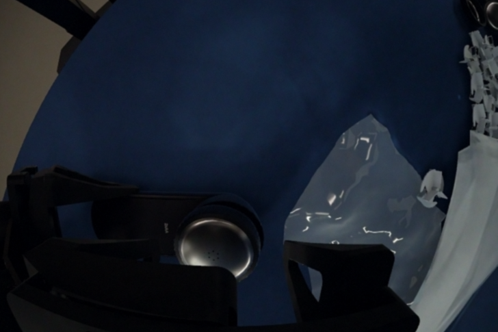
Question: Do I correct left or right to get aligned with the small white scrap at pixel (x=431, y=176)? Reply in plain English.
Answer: Confirmed: right.

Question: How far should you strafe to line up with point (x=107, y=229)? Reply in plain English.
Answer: Around 100 mm left.

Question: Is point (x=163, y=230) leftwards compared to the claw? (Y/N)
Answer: Y

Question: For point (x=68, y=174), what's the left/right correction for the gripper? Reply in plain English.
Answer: 129 mm left or so.

